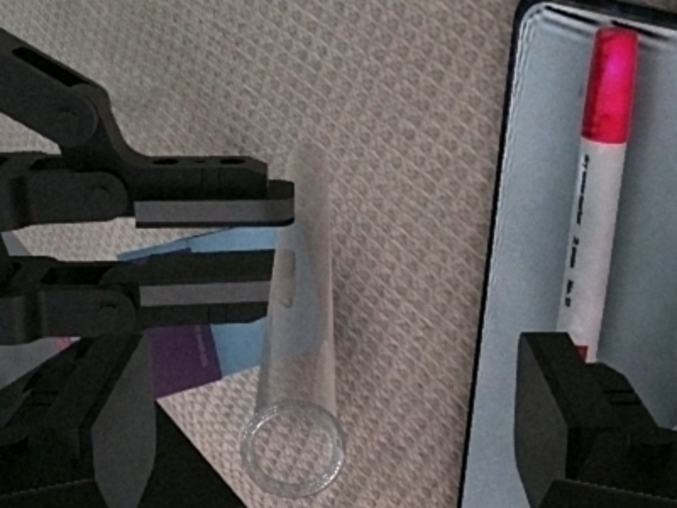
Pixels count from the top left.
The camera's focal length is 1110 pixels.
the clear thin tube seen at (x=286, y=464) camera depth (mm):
174
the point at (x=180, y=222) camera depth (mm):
262
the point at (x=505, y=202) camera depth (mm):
447
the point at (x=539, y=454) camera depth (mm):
150
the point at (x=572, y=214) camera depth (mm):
404
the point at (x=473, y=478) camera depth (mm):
494
